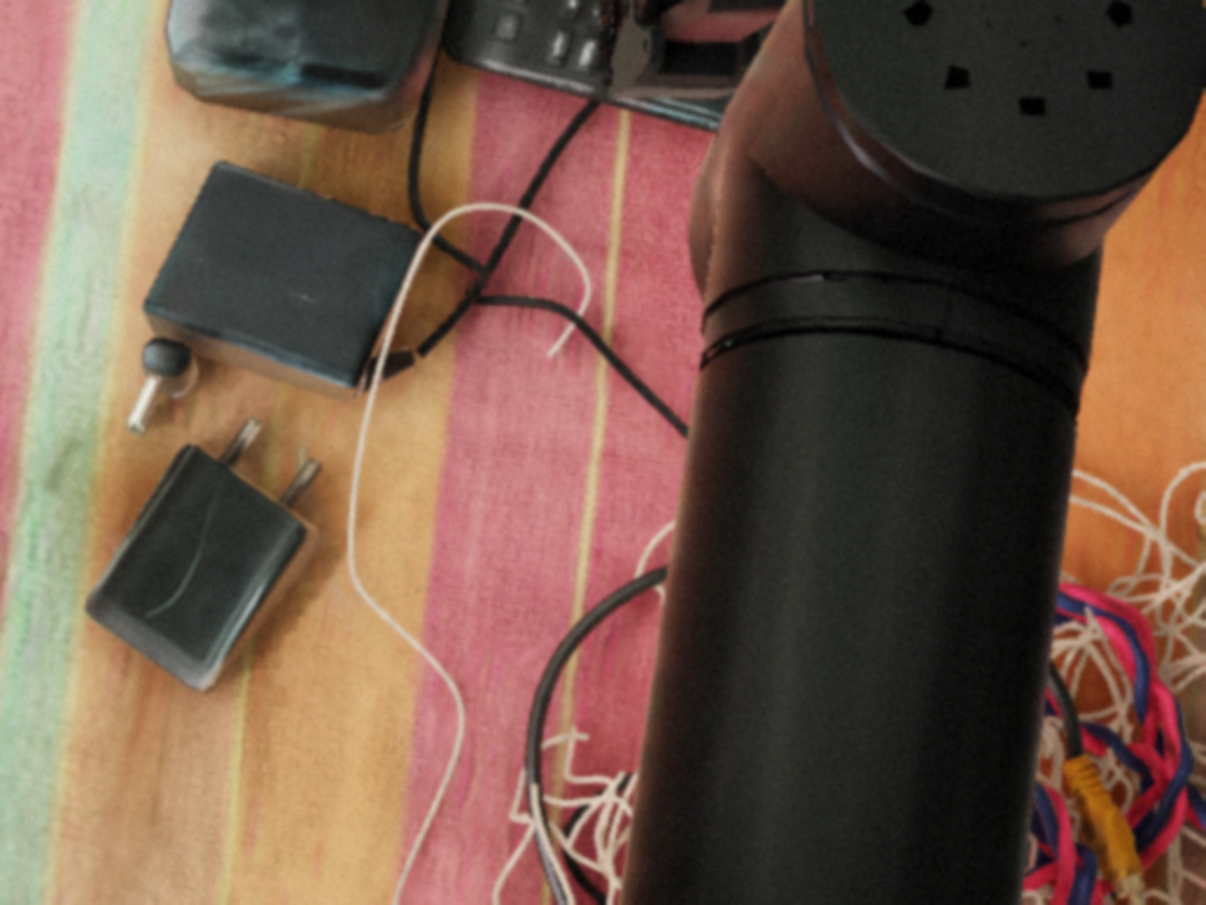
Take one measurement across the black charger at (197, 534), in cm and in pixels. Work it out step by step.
Real size ≈ 4.6 cm
Edges: (147, 499), (284, 596)
Size in pixels = sqrt((284 - 147)^2 + (596 - 499)^2) = 168 px
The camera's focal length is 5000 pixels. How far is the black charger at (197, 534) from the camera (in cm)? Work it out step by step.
Distance = focal length * real size / size in pixels = 5000 * 4.6 / 168 = 136.9 cm
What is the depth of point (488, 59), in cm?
135.1
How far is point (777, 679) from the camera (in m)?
0.920
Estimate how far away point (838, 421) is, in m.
0.937
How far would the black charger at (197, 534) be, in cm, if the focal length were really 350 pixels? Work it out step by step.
Distance = focal length * real size / size in pixels = 350 * 4.6 / 168 = 9.6 cm
